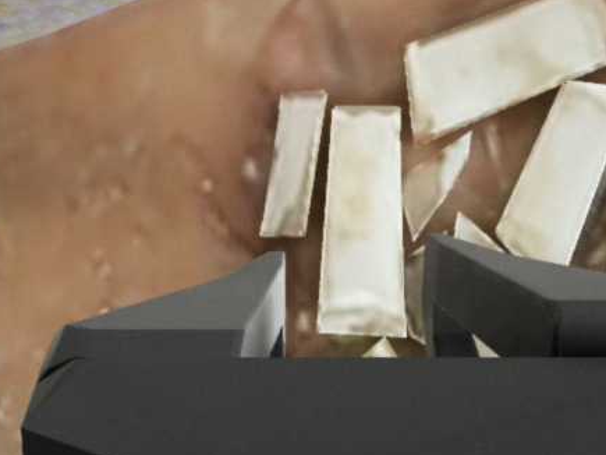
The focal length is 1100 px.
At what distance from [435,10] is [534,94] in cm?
2.4

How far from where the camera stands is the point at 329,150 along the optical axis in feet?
0.662

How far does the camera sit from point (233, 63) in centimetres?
20.5

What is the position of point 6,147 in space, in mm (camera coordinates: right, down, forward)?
(-56, -15, 205)

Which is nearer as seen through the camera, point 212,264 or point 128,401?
point 128,401

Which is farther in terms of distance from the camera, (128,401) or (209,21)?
(209,21)

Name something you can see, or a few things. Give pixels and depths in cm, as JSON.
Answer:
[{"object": "slot insulator", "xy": [361, 265], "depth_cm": 19.5}]

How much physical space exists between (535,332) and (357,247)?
0.278 feet

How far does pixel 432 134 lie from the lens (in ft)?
0.654

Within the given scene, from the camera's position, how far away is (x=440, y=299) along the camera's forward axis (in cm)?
16.4

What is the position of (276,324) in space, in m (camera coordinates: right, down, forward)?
(-0.004, 0.013, 0.154)

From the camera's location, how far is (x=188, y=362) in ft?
0.340

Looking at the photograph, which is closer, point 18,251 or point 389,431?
point 389,431

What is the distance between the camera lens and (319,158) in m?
0.202

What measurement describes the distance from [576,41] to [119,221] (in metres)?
0.089

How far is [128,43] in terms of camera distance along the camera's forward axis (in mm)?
206

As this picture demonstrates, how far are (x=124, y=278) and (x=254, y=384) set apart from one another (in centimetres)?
10.3

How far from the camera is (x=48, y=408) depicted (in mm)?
98
